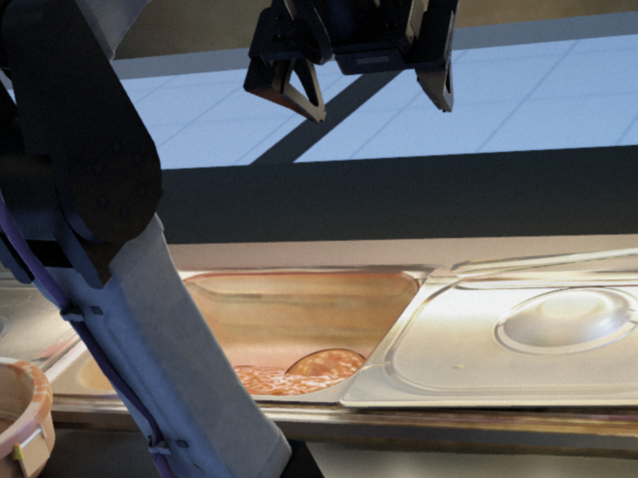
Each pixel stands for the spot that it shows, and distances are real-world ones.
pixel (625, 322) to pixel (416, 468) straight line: 0.2 m
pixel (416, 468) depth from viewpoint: 1.1 m
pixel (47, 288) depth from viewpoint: 0.7 m
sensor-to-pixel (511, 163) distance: 1.7 m
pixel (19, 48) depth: 0.7 m
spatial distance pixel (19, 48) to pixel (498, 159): 1.1 m
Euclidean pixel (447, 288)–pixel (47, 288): 0.7 m
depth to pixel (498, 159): 1.7 m
